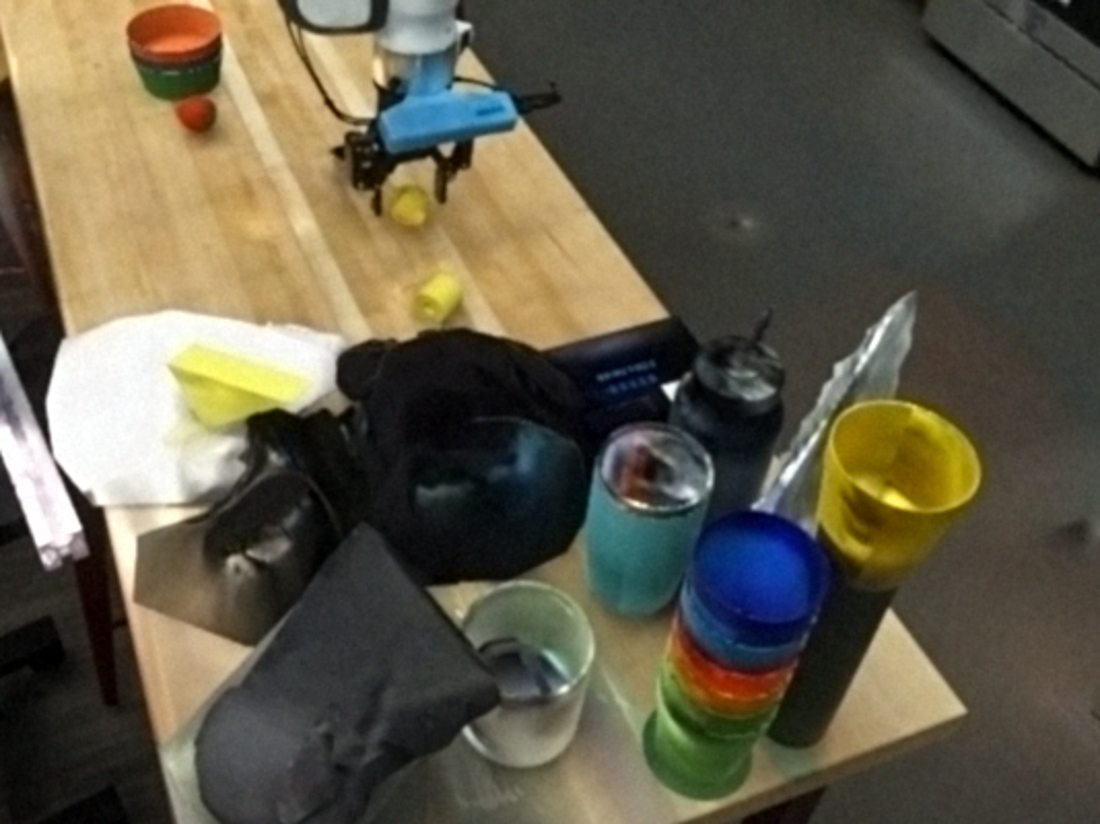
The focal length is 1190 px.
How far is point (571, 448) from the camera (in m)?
1.028
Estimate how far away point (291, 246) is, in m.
1.317
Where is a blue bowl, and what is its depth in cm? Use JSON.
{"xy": [769, 598], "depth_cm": 80.1}
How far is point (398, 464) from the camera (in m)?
1.017
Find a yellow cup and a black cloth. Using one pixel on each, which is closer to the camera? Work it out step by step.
Yellow cup: pixel (913, 476), depth ~ 76.0 cm
Black cloth: pixel (454, 400), depth ~ 104.1 cm
Compare the depths: 76.0 < 104.1
Answer: yellow cup
